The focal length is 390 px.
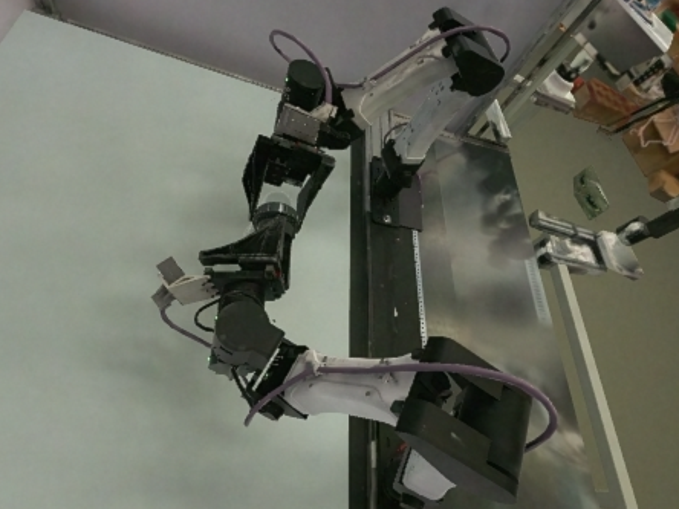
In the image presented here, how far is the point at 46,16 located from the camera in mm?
898

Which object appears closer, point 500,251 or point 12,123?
point 12,123

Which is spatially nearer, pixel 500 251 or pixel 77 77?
pixel 77 77

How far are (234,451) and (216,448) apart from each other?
0.089 feet

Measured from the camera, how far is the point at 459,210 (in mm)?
1021

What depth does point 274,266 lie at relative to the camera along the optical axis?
508 mm

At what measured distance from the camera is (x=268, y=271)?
0.50 meters

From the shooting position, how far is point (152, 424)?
58.5cm

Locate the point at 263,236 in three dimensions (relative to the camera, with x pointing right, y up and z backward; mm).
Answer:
(-100, 24, -538)

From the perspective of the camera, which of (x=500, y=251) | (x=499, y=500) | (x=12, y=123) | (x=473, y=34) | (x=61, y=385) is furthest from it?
(x=500, y=251)

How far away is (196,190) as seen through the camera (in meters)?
0.79

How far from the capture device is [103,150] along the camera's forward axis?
2.500 feet

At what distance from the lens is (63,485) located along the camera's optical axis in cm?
52.5

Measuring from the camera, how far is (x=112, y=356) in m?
0.61

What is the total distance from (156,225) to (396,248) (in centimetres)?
48.6

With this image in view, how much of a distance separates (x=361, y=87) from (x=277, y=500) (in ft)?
2.14

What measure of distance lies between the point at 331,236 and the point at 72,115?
0.53m

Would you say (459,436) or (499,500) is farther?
(499,500)

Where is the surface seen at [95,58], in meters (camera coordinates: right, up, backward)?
(-0.496, 0.401, -0.853)

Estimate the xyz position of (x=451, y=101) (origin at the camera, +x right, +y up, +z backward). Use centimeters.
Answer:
(19.8, 26.5, -66.5)

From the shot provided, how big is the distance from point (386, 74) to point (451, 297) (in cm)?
50.1

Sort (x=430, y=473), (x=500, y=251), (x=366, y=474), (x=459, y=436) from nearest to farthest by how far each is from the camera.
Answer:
(x=459, y=436) → (x=430, y=473) → (x=366, y=474) → (x=500, y=251)

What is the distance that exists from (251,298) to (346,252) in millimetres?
361
